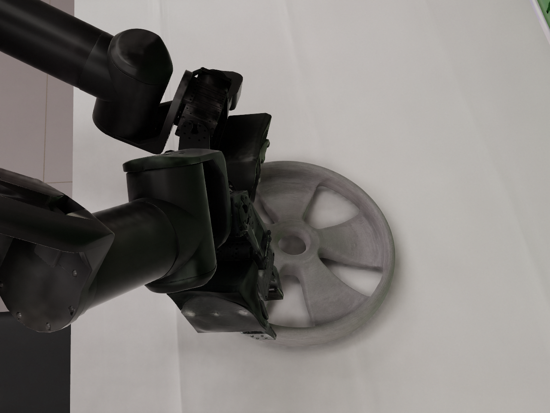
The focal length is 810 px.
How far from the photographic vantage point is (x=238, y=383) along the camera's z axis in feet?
3.474

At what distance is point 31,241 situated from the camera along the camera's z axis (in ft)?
1.784

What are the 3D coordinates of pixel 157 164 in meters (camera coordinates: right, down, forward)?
(-0.109, -0.039, 0.749)

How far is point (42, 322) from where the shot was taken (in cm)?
62.6

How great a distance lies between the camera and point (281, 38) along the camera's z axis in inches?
56.54

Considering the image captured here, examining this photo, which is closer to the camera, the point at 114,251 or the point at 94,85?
the point at 114,251

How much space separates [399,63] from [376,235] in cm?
38.7

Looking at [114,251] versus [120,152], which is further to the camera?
[120,152]

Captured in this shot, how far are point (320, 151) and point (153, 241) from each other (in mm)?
635

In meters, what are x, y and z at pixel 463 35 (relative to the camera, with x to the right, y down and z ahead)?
(0.345, -0.312, 1.486)

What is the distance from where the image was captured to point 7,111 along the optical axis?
2.375 m

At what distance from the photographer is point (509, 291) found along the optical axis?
117.9 cm

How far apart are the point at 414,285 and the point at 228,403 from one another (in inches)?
12.68

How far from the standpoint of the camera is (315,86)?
54.23 inches

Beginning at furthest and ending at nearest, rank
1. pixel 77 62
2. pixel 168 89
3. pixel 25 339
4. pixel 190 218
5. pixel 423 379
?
pixel 25 339, pixel 168 89, pixel 423 379, pixel 77 62, pixel 190 218

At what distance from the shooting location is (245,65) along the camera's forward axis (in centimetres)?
139.0

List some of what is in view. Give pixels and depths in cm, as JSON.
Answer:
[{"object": "gray spoked wheel", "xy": [287, 178], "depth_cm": 123.4}]

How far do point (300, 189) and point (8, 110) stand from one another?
1.433m
